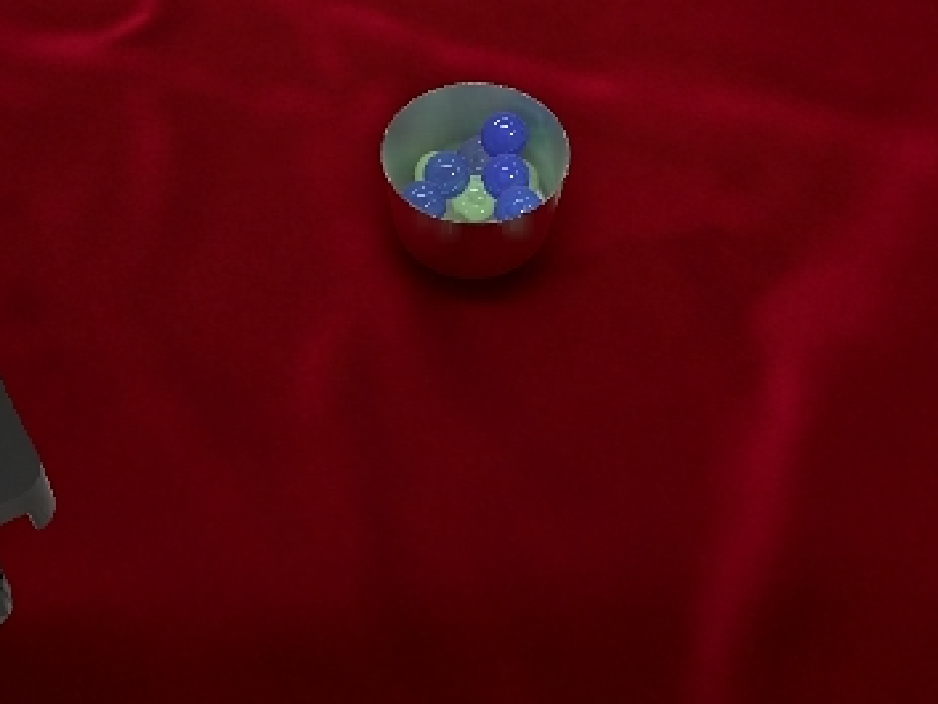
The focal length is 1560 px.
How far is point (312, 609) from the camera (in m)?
0.399
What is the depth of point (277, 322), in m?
0.447
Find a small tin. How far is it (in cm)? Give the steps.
Position in the image: (421, 126)
Edges: (474, 83), (474, 278)
Apparent span = 278 − 83 = 195 px
True span ≈ 5.7 cm
Distance from the camera = focal length × true span ÷ apparent span = 1560 × 5.7 ÷ 195 = 45.6 cm
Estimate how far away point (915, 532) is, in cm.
40.4
